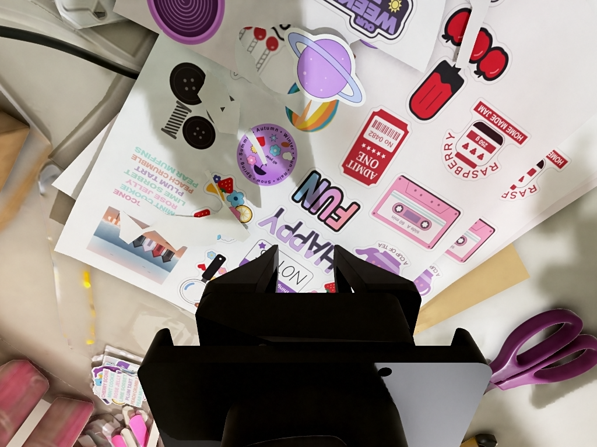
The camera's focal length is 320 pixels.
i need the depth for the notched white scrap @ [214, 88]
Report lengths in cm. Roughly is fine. 17 cm
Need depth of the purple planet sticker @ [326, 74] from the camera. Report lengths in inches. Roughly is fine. 7 in
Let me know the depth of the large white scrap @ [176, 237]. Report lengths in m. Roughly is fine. 0.22 m
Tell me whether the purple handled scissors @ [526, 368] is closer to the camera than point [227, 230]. no
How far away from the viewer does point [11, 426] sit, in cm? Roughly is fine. 25 cm
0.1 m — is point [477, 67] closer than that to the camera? no
